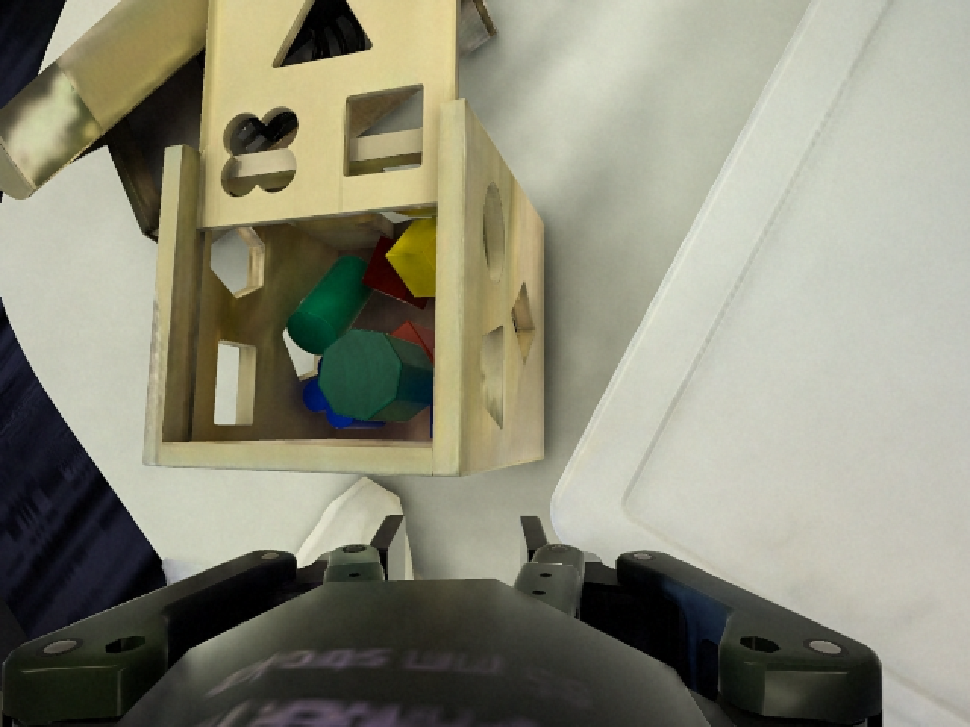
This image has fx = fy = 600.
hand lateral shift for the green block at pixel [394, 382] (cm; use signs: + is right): -3.1
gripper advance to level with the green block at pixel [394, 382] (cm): 5.9
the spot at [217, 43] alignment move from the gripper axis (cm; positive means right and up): [-11.6, 20.6]
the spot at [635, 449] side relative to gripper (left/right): right
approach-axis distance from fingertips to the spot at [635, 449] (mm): 19
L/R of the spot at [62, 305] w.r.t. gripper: left
